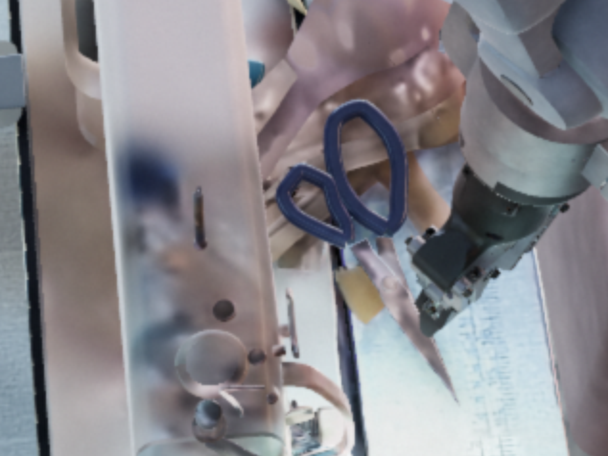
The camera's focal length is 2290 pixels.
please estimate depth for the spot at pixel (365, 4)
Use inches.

55.7

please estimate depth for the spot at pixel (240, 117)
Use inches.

44.2

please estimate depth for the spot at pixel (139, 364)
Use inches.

41.9

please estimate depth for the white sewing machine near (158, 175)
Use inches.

43.5

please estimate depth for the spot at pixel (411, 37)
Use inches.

55.4

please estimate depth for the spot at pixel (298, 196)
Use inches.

53.2

